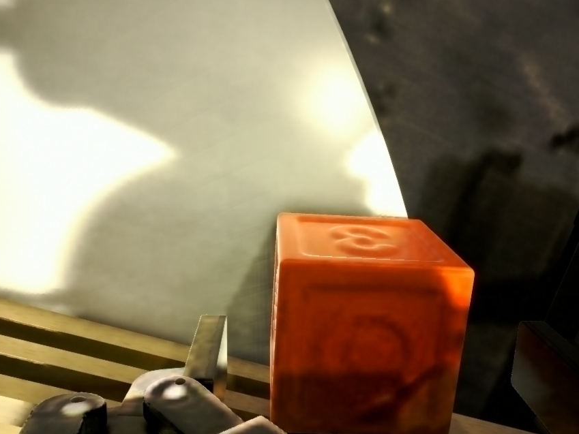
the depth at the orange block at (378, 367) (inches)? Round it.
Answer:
6 inches
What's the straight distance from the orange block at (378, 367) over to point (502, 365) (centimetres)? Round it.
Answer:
98 centimetres
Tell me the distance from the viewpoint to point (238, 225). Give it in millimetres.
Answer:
190 millimetres
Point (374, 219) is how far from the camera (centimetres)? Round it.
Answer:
19 centimetres
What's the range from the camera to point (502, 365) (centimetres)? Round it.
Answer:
101 centimetres
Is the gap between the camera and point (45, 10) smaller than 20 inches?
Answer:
yes
